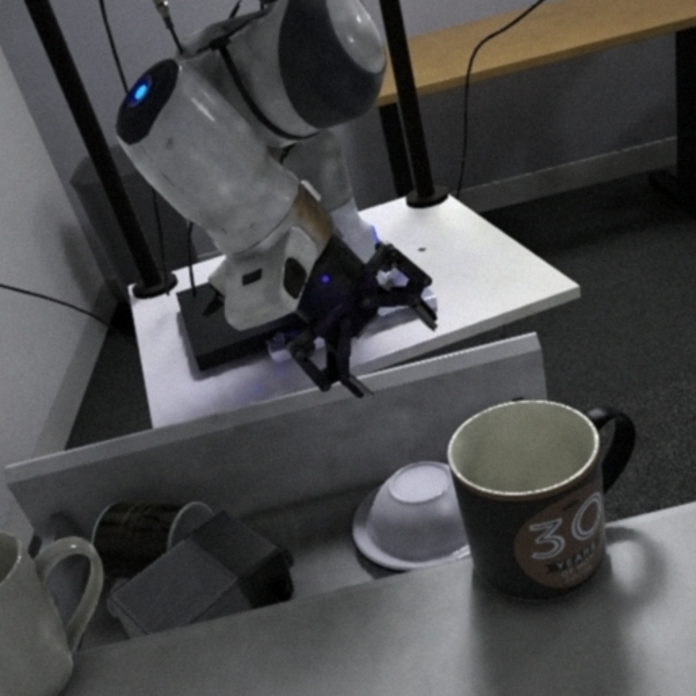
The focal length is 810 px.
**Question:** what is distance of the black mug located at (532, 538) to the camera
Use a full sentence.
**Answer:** In this image, the depth of the black mug located at (532, 538) is roughly 45.9cm.

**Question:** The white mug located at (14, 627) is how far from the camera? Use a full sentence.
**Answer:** The distance from the camera to the white mug located at (14, 627) is 47.4cm.

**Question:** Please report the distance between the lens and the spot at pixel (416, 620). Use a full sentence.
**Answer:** The spot at pixel (416, 620) lies at roughly 50.0cm from the camera.

